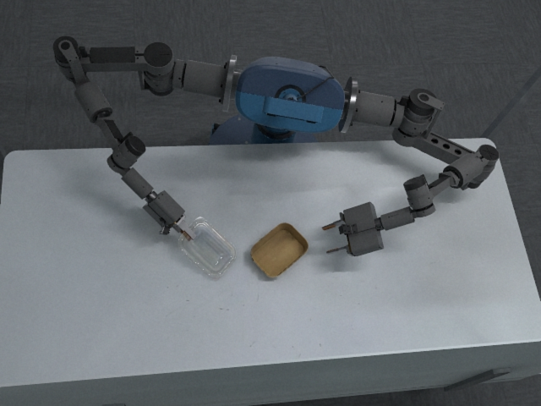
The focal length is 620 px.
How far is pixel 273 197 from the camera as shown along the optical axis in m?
1.940

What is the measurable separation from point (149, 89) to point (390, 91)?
1646mm

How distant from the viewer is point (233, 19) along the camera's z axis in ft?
10.614

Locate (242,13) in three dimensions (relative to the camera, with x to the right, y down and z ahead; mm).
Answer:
(-150, -1006, 3262)

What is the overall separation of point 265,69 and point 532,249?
1.815 metres

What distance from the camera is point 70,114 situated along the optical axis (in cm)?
287.6

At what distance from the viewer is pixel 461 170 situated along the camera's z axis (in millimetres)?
1733

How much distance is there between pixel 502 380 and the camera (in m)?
1.816

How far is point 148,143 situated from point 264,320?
4.500 ft

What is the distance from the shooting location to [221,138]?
2623 millimetres

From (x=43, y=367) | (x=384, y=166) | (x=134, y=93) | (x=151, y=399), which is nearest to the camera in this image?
(x=151, y=399)

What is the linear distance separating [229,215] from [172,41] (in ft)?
5.079

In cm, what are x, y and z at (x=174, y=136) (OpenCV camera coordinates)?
(-45.2, -31.3, 289.8)

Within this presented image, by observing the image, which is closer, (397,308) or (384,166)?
(397,308)

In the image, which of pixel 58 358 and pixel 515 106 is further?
pixel 515 106

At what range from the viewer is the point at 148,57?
1.721m

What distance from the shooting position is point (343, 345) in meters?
1.771
